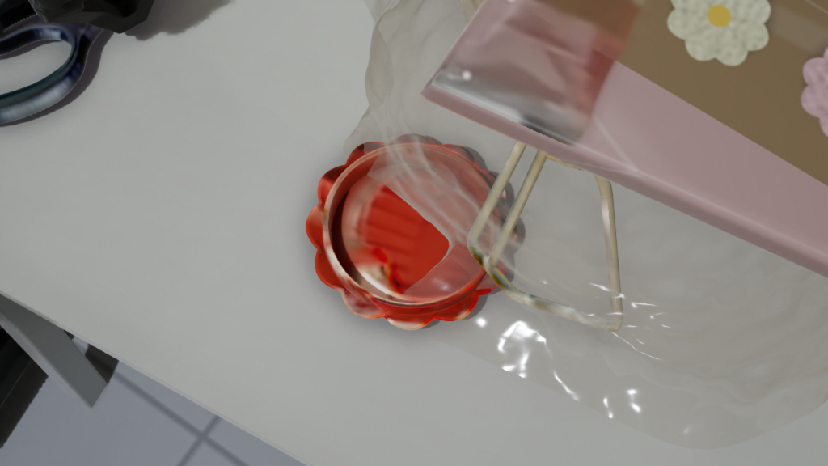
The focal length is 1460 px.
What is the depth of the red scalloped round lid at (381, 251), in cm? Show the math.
Real size ≈ 7.8 cm
Endpoints: (318, 182), (444, 321)
Size in the image = √((444 - 318)² + (321 - 182)²) = 188 px
Distance = focal length × real size / size in the image = 1460 × 7.8 / 188 = 60.6 cm
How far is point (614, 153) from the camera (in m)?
0.462
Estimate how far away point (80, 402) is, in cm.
132.6
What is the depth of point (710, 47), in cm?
47.6
